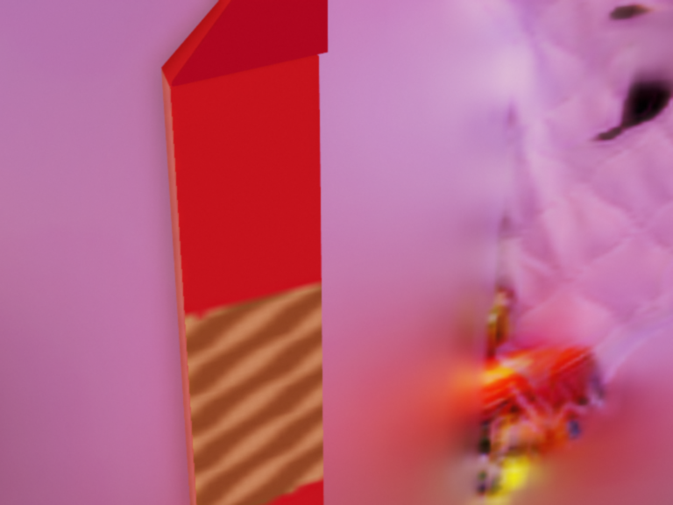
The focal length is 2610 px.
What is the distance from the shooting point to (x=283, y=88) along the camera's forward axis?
0.554 metres

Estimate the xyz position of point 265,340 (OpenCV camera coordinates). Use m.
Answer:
(-0.016, 0.020, 0.606)

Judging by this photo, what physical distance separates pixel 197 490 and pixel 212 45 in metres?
0.139

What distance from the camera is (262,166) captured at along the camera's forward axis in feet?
1.862

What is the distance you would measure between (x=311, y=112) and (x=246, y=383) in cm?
8.2

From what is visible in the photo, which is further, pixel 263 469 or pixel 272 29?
pixel 263 469

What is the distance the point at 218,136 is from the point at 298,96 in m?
0.019

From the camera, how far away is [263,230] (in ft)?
1.906

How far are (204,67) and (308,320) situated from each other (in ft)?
0.282

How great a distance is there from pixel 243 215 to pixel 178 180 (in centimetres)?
2.1

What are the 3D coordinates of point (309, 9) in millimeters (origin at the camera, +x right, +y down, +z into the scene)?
(-6, -50, 541)

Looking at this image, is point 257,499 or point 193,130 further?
point 257,499

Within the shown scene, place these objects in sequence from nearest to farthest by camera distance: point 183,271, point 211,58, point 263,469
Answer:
point 211,58 < point 183,271 < point 263,469

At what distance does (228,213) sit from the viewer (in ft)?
1.883

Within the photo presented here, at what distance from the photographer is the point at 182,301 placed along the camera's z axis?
1.931 ft

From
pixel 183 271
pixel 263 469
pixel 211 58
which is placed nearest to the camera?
pixel 211 58

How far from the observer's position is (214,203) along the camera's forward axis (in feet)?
1.872

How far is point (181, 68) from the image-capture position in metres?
0.541

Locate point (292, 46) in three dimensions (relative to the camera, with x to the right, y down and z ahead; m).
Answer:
(-0.009, -0.043, 0.546)

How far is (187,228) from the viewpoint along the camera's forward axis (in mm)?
573

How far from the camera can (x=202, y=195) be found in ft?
1.862

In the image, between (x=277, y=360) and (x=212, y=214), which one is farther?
(x=277, y=360)
